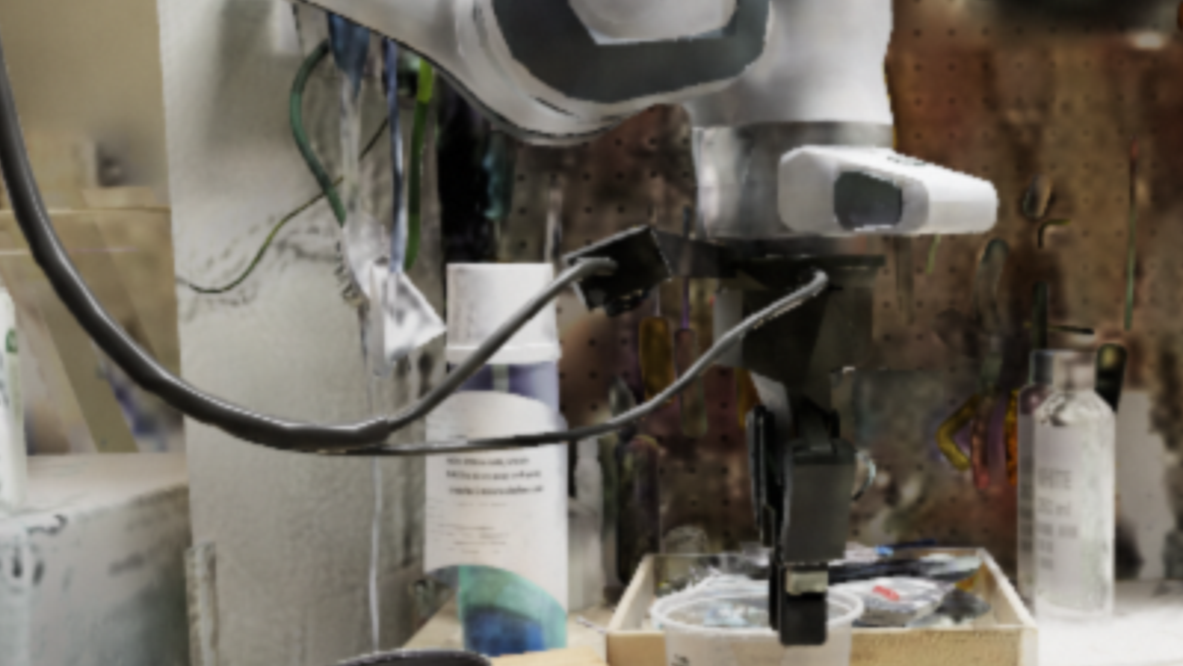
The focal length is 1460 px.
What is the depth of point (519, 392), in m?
0.885
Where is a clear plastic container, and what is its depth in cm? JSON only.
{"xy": [705, 652], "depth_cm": 75.8}
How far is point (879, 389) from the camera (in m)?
1.122
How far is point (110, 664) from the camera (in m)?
1.288
